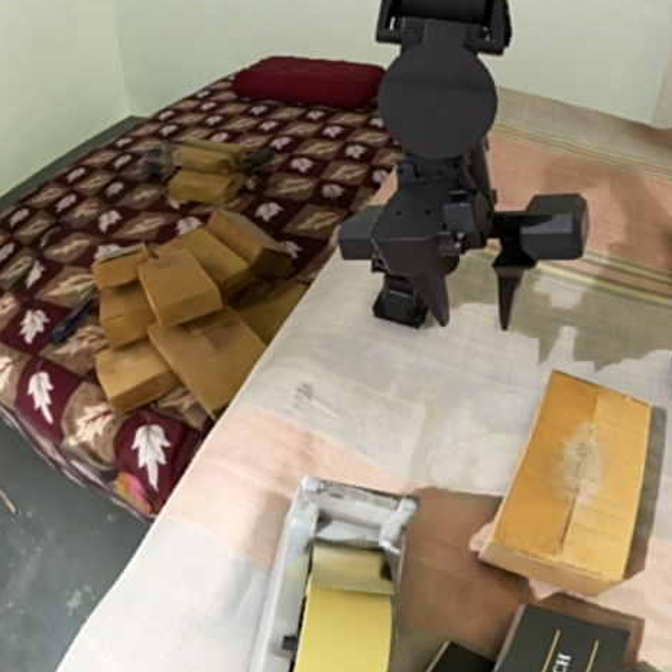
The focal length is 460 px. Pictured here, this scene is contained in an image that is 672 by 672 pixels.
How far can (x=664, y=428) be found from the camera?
1.447 feet

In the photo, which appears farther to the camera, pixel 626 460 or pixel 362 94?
pixel 362 94

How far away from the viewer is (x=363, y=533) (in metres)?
0.327

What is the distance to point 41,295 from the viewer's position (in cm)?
94.5

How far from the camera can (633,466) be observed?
1.169ft

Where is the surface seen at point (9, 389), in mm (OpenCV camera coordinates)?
(-656, 135, 774)

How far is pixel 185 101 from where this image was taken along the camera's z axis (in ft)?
5.849

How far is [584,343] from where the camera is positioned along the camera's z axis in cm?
53.3

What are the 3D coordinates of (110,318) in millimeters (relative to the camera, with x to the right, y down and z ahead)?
(-389, -17, 736)

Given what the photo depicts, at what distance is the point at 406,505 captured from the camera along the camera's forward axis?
0.309 m

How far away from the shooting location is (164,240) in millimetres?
1086

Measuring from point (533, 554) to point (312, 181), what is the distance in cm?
114.4

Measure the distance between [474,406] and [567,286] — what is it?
261mm

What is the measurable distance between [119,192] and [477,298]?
116.0cm

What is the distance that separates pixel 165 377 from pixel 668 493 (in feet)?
2.403

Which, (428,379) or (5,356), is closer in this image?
(428,379)

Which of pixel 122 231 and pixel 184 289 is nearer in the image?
pixel 184 289
